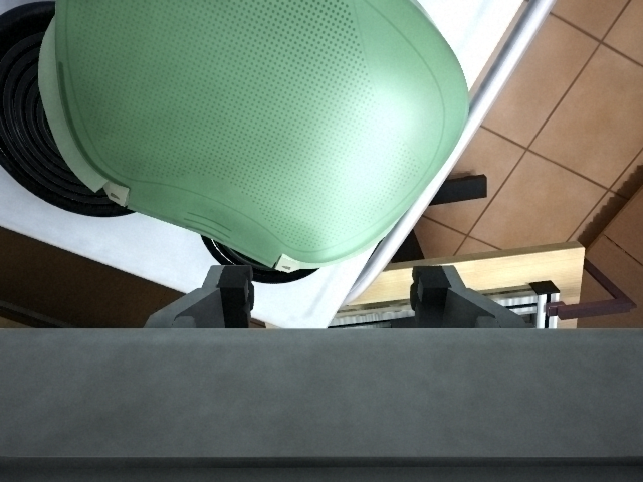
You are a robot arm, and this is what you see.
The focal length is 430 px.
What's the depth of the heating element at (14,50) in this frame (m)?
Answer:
0.47 m.
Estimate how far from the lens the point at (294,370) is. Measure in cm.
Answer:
10 cm.
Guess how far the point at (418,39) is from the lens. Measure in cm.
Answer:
28 cm.
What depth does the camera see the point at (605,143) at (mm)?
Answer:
1437 mm.
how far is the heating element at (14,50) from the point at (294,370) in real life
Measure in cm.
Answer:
55 cm.
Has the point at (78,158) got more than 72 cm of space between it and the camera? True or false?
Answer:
False.
